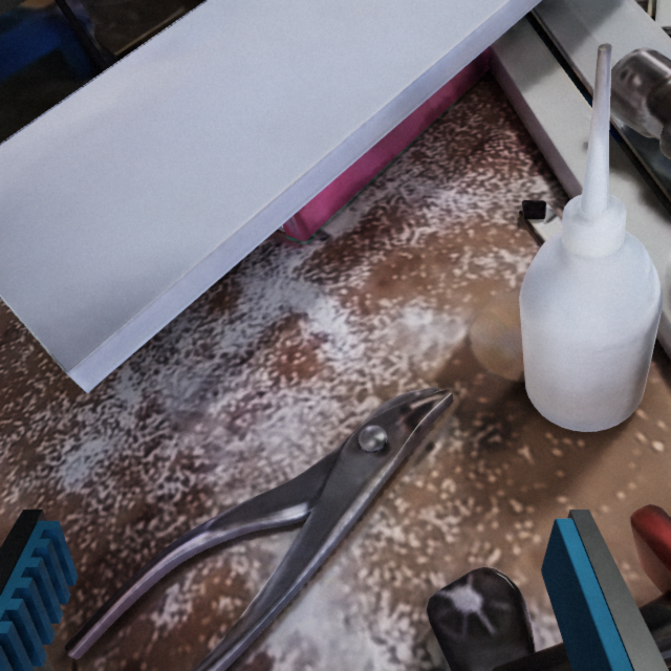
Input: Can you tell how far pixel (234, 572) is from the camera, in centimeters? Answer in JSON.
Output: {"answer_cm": 27.7}
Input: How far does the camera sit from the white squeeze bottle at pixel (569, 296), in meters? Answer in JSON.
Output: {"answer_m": 0.216}
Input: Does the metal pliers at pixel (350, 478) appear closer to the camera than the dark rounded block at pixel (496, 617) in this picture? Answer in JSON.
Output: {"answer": false}
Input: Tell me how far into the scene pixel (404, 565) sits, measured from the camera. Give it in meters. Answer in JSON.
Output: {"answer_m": 0.261}
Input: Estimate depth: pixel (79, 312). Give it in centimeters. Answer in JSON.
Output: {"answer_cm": 27.8}
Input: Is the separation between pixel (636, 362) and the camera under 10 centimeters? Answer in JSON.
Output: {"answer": false}
